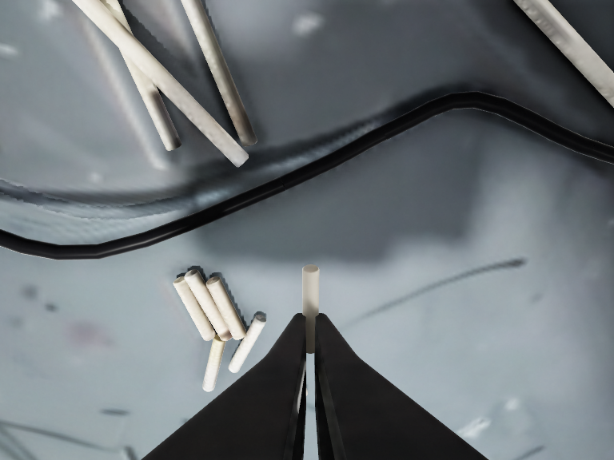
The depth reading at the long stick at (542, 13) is 116 millimetres.
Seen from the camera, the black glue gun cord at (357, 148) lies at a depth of 132 millimetres.
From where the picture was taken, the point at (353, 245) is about 154 millimetres away.
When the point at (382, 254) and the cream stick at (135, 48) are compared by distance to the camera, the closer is the cream stick at (135, 48).
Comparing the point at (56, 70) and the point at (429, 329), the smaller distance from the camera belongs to the point at (56, 70).
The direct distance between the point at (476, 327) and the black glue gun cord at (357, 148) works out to 93 millimetres.
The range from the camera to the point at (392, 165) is 141 millimetres.
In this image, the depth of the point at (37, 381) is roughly 185 millimetres.
